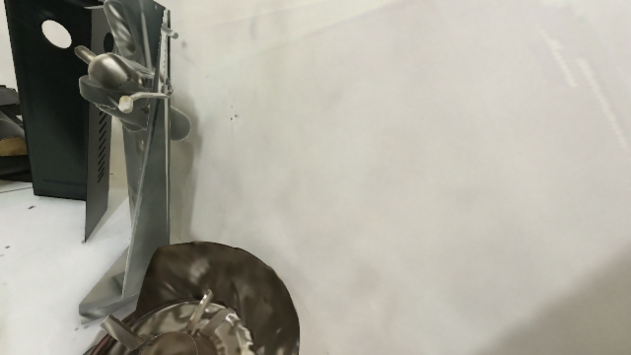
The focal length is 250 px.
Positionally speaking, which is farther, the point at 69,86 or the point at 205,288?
the point at 69,86

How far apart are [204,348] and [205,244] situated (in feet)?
0.265

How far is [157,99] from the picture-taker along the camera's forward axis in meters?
0.164

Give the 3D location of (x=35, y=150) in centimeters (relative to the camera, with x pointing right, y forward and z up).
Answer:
(-31.8, 28.2, 3.1)

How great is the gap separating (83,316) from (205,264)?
114mm

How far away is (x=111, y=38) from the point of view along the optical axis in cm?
25.3

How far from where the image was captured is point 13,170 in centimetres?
28.5

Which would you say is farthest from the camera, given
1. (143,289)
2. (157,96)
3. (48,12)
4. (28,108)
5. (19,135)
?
(19,135)

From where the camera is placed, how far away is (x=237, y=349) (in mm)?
204

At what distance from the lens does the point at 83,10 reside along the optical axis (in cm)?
23.7

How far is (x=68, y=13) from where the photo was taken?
0.772 feet

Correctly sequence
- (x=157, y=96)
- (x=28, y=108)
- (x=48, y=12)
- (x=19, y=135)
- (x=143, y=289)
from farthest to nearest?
1. (x=19, y=135)
2. (x=28, y=108)
3. (x=48, y=12)
4. (x=143, y=289)
5. (x=157, y=96)

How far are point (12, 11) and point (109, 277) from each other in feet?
0.861

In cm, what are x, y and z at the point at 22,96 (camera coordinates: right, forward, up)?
(-30.2, 25.5, 8.4)

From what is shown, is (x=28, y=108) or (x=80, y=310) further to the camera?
(x=28, y=108)

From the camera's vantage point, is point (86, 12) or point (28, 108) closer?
point (86, 12)

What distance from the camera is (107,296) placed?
238 millimetres

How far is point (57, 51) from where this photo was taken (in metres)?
0.246

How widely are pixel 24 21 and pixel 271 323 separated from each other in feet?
1.167

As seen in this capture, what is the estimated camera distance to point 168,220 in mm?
239

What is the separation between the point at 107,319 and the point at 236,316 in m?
0.099

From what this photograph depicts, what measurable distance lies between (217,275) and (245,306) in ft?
0.126

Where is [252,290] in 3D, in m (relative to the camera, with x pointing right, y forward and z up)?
(-0.057, 0.226, -0.103)
